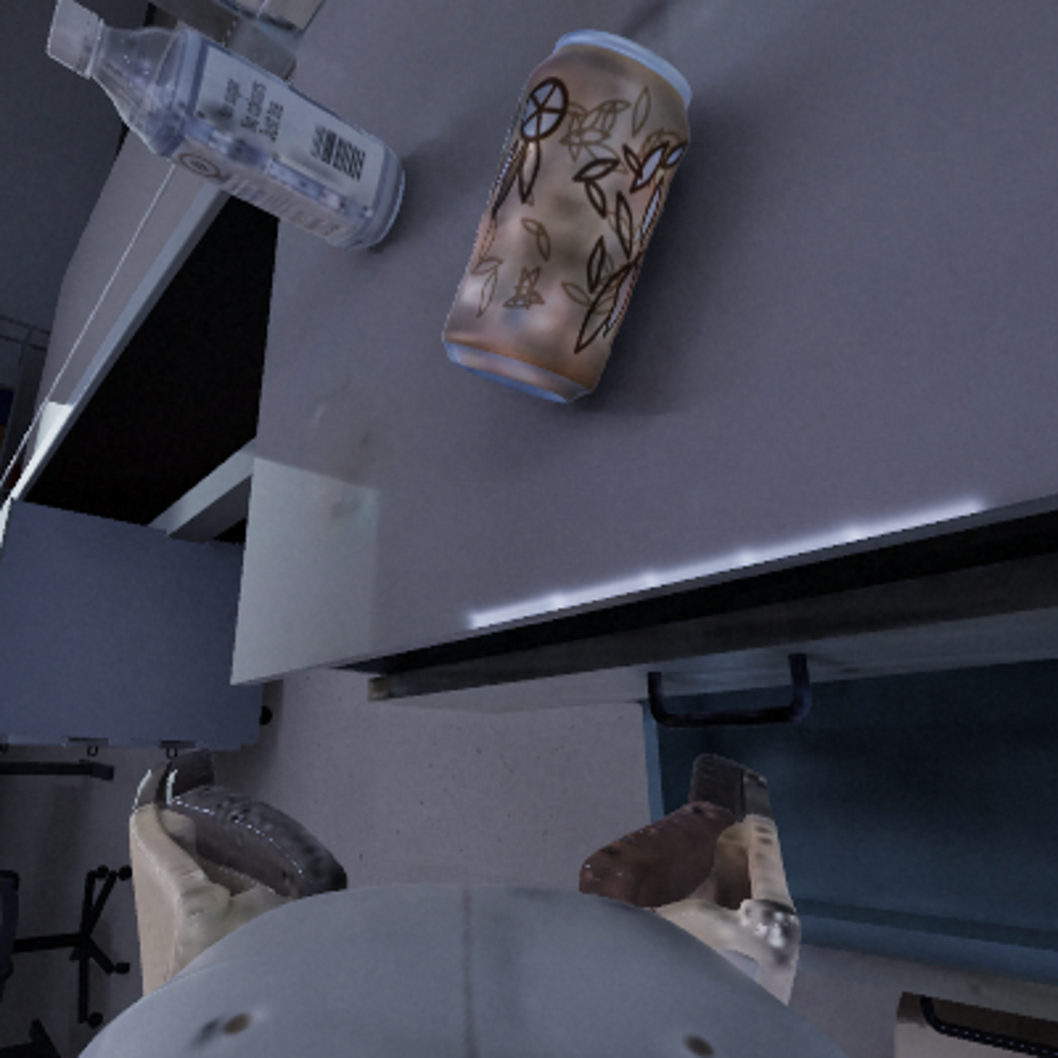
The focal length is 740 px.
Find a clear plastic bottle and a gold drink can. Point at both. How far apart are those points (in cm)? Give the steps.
Clear plastic bottle: pixel (181, 96), depth ≈ 38.4 cm
Gold drink can: pixel (569, 236), depth ≈ 24.8 cm
Difference across the image ≈ 22.2 cm
Depth difference = 38.4 - 24.8 = 13.6 cm
Distance = sqrt(difference across the image^2 + depth difference^2) = sqrt(22.2^2 + 13.6^2) = 26.0 cm
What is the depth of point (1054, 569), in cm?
25.8
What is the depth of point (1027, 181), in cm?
18.6
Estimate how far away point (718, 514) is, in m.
0.237
